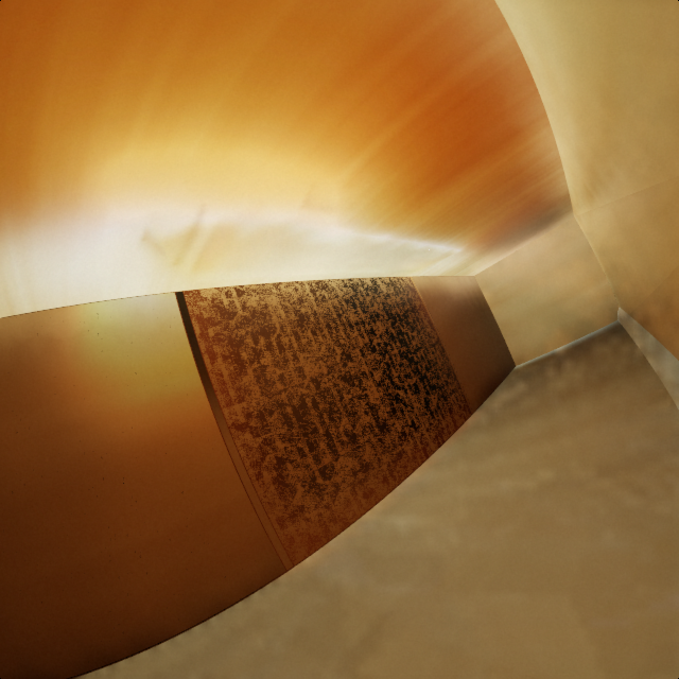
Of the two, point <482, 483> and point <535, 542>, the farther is point <482, 483>.
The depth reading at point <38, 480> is 11.0 inches.
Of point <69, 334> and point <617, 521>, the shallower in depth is point <617, 521>.
